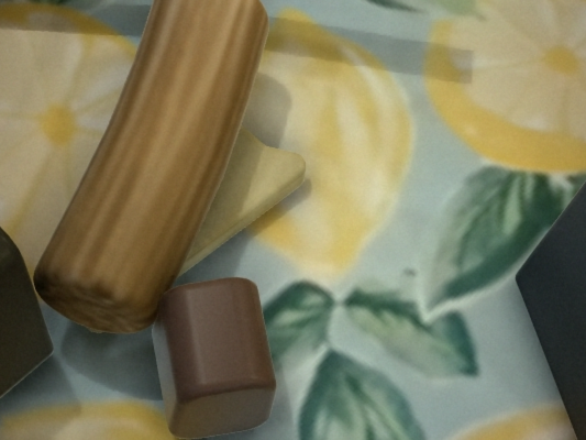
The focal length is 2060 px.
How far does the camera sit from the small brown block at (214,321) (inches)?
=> It's roughly 20.1 inches from the lens.
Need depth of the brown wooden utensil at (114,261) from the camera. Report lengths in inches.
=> The camera is 20.1 inches from the brown wooden utensil at (114,261).
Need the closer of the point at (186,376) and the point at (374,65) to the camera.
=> The point at (186,376), it seems.
